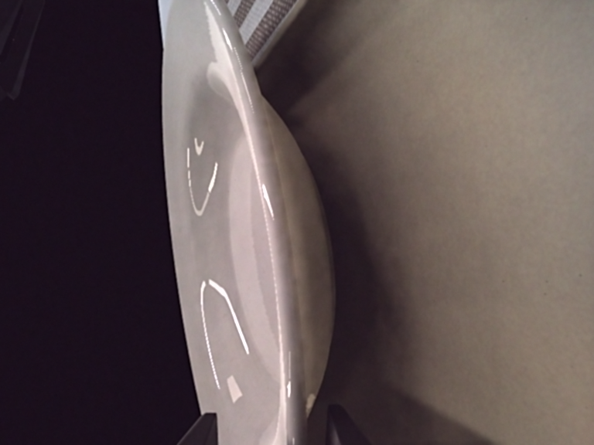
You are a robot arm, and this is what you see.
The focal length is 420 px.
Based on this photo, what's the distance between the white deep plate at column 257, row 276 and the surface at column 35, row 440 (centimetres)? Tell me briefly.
Straight line: 158.9 centimetres.
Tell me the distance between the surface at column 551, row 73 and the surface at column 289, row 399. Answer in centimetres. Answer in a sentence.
My estimate is 7.4 centimetres.
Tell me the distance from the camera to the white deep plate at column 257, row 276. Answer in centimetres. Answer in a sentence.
Its depth is about 19.6 centimetres.
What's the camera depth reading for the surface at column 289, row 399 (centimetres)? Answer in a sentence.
I'd say 8.4 centimetres.
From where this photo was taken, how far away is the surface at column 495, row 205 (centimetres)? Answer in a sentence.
It's 7.9 centimetres away.
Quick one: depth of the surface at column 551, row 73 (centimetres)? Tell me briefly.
Somewhere near 6.6 centimetres.
